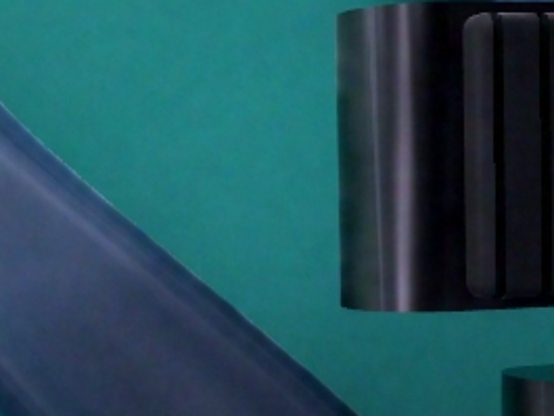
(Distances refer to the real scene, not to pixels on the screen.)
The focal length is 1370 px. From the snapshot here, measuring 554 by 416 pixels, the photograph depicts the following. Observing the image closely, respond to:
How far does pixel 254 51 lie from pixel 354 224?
10.7cm

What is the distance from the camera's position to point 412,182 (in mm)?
102

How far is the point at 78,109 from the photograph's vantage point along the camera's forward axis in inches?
7.88

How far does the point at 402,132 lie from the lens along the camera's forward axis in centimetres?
10.2

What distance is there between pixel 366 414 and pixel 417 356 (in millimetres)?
11

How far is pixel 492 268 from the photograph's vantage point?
10.0cm

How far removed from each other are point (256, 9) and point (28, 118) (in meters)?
0.040

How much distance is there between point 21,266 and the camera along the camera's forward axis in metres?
0.125

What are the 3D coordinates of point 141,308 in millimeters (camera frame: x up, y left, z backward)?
(-9, 12, -120)

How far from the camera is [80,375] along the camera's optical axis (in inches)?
4.58

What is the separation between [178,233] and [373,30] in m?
0.092

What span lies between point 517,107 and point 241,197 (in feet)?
0.318

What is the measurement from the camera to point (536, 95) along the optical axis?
0.331 ft

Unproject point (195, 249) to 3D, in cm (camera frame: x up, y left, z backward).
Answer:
(-0.6, 1.1, -19.0)

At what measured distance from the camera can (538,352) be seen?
186mm

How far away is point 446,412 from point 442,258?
8.3cm

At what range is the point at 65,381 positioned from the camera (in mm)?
116

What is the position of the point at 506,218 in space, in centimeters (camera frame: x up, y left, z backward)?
(-0.1, -1.6, -10.0)
